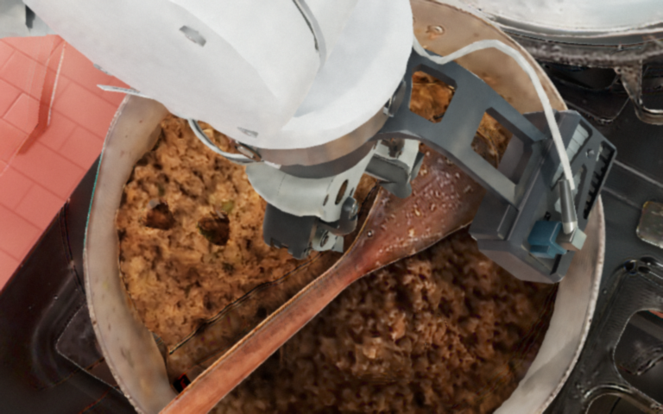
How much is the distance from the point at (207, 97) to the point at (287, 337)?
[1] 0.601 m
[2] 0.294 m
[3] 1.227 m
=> [2] 0.294 m
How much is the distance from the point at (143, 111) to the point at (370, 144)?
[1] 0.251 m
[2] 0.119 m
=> [1] 0.251 m
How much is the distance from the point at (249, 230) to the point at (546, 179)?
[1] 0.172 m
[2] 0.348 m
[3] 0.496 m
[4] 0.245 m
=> [4] 0.245 m
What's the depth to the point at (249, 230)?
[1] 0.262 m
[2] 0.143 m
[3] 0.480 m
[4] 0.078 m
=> [3] 0.480 m
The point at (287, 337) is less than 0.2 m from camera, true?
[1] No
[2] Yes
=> [1] No
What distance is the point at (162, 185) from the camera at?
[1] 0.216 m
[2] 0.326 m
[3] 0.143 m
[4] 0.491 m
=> [4] 0.491 m
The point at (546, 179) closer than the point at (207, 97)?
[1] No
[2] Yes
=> [1] No
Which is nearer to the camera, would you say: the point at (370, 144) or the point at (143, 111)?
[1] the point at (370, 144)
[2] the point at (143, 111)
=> [1] the point at (370, 144)
